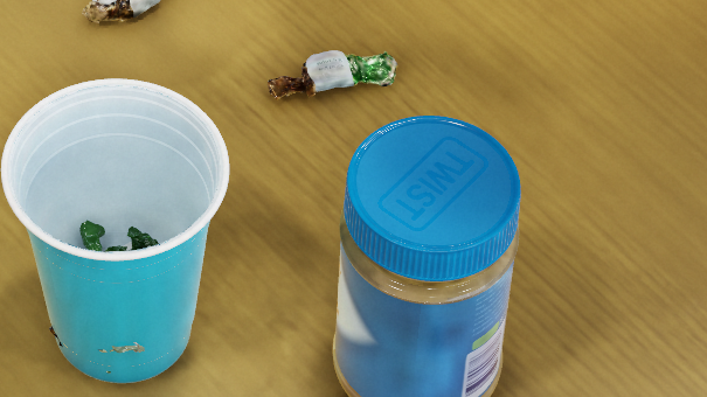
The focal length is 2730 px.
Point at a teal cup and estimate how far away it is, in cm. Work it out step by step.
Position in the image: (165, 138)
Edge pixels: (84, 81), (180, 355)
Size in pixels = sqrt((180 - 84)^2 + (355 - 81)^2) = 290 px
Actual size ≈ 13.3 cm
Depth = focal length * actual size / size in pixels = 2730 * 13.3 / 290 = 125.2 cm
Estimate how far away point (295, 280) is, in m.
1.25
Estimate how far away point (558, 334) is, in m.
1.23
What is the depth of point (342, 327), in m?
1.18
